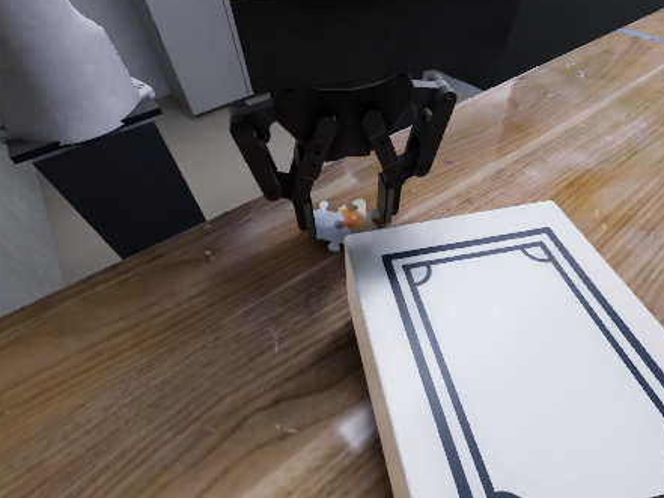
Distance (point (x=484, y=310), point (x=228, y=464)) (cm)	15.9
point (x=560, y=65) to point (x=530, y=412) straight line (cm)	54.8
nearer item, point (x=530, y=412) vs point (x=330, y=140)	point (x=530, y=412)
